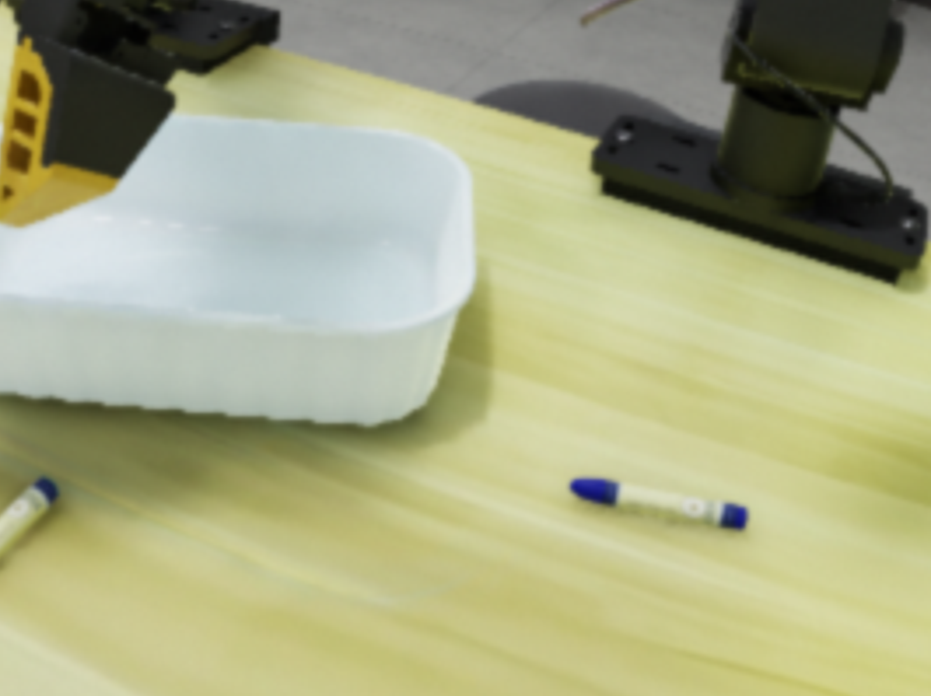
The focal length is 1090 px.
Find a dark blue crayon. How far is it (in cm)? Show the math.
Location: (649, 505)
Opposite edges: (571, 485), (748, 519)
Size in pixels = √((748 − 571)² + (519 − 485)²) = 180 px
Real size ≈ 7.2 cm
Distance = focal length × real size ÷ size in pixels = 1090 × 7.2 ÷ 180 = 43.6 cm
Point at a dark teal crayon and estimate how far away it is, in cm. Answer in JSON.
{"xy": [8, 533], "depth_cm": 35.7}
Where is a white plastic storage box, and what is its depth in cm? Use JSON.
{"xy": [99, 295], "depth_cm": 48.7}
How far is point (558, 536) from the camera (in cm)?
41.2
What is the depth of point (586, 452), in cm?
45.4
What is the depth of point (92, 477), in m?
0.40
